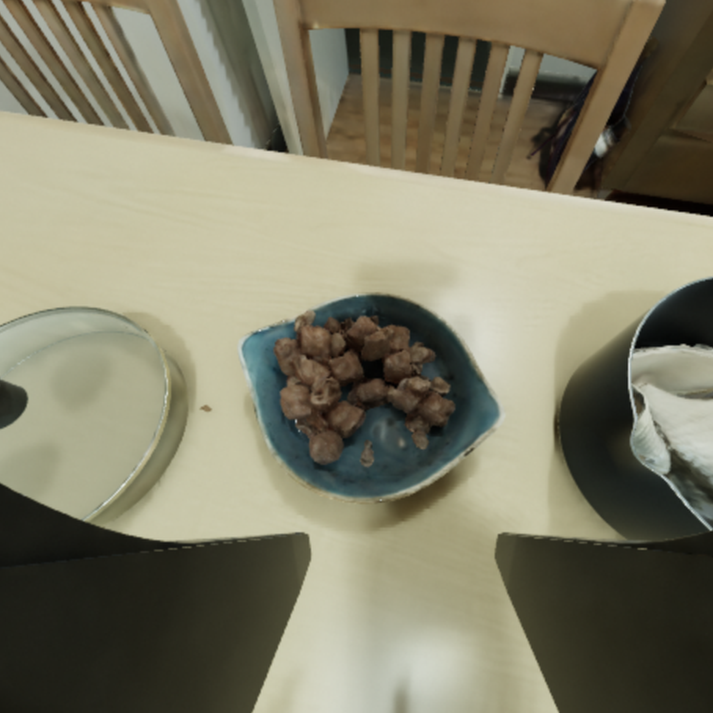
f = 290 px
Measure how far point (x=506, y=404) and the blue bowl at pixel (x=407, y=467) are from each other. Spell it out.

Eleven centimetres.

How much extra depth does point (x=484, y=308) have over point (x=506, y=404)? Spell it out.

Five centimetres.

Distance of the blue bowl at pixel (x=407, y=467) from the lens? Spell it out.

Twenty-two centimetres.

